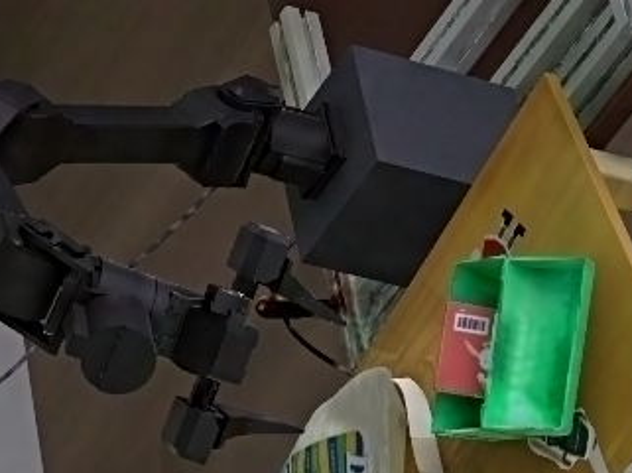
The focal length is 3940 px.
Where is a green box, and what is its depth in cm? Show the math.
Position in the image: (516, 294)
Endpoints: (499, 441), (525, 258)
Size in the image = √((525 - 499)² + (441 - 258)²) = 185 px
Physical size ≈ 15.0 cm
Distance = focal length · physical size / size in the image = 3940 · 15.0 / 185 = 319.5 cm
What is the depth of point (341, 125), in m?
3.463
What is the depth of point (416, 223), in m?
3.466
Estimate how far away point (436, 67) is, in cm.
351.7
